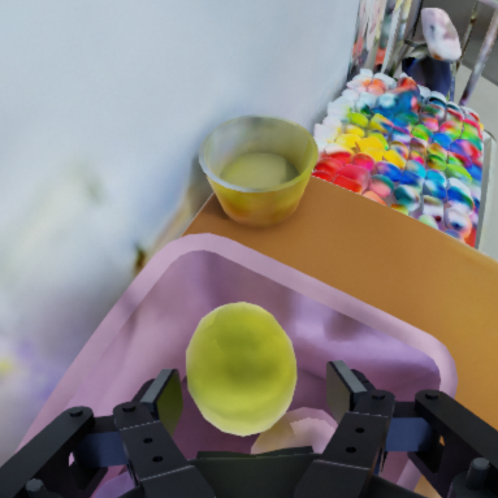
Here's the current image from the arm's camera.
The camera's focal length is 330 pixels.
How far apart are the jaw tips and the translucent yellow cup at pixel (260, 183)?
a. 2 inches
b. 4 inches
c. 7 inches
c

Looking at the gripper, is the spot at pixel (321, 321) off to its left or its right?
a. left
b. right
b

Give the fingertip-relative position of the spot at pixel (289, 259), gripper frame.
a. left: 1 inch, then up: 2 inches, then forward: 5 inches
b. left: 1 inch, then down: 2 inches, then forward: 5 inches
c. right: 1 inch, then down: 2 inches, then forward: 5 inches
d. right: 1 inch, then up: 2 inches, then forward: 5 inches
d

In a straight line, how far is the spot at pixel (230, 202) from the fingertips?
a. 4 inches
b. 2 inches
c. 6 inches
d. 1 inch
c

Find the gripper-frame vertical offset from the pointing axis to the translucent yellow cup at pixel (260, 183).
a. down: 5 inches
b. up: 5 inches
b

